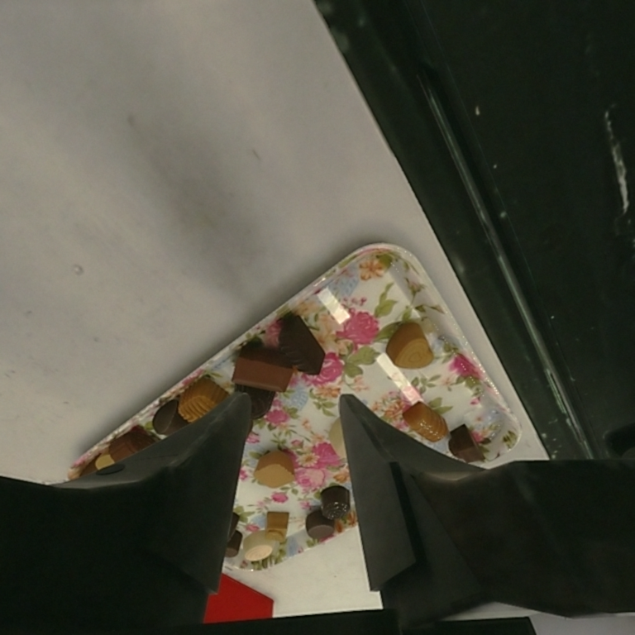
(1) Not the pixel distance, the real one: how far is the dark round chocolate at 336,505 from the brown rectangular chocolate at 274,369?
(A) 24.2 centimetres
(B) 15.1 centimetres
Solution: B
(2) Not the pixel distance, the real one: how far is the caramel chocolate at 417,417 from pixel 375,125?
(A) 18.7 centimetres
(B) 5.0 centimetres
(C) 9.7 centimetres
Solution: A
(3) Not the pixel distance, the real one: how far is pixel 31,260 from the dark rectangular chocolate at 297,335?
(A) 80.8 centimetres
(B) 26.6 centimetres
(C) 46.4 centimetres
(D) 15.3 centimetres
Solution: D
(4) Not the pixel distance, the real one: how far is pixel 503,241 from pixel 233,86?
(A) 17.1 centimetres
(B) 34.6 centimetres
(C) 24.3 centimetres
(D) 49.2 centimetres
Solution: A
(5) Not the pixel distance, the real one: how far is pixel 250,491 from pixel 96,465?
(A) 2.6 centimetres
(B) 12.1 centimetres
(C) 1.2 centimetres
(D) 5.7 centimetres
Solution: B
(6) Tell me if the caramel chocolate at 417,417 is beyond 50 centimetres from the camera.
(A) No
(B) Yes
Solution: A
